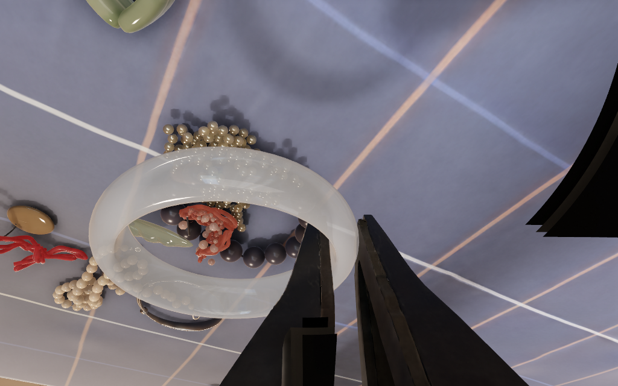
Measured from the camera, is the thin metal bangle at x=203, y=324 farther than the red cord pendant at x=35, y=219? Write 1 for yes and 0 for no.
1

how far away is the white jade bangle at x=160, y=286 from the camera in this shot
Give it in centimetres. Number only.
11.6

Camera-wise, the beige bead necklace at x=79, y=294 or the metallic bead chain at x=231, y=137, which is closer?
metallic bead chain

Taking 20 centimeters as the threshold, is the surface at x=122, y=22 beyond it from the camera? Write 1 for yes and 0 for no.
0

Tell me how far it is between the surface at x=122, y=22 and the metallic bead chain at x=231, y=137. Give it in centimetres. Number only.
5.7

